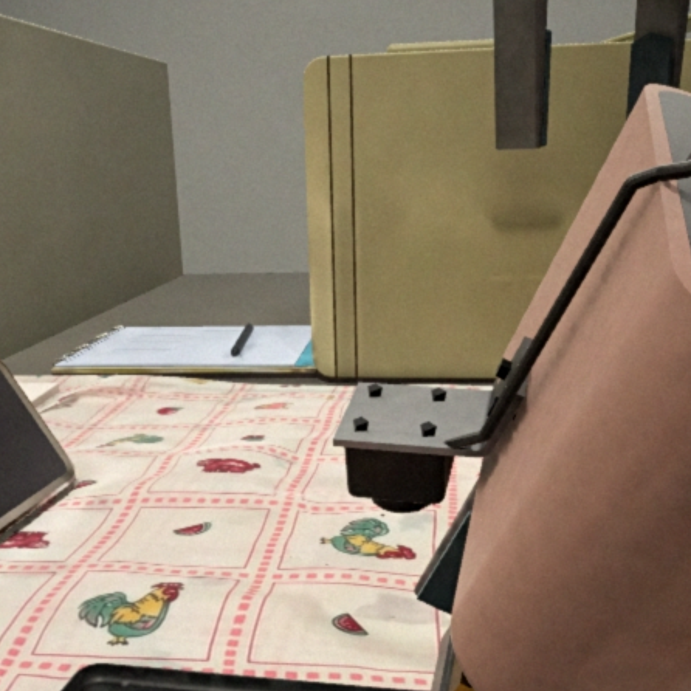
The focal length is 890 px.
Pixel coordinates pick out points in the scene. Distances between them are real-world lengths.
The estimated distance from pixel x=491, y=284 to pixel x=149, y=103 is 0.846 meters.
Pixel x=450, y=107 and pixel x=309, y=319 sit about 0.398 meters from each other.
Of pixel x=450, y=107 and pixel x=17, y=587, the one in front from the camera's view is pixel x=17, y=587.
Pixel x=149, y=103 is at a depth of 1.373 meters.
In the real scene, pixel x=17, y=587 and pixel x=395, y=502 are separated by 0.234 meters, point to point.
